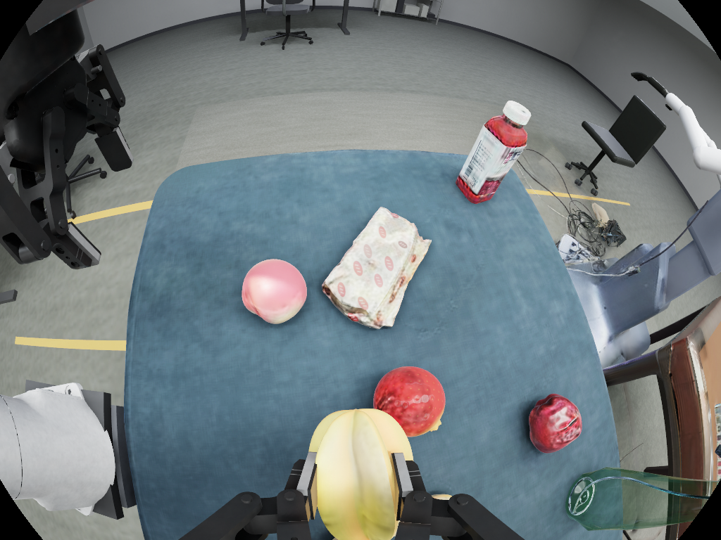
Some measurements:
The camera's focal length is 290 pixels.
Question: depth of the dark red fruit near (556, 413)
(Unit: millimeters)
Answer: 248

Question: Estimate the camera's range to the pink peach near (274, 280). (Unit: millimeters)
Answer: 283

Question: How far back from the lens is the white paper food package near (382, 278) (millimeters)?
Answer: 335

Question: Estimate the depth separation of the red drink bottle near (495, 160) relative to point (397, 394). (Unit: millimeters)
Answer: 133

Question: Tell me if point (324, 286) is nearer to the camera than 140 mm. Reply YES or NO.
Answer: NO.

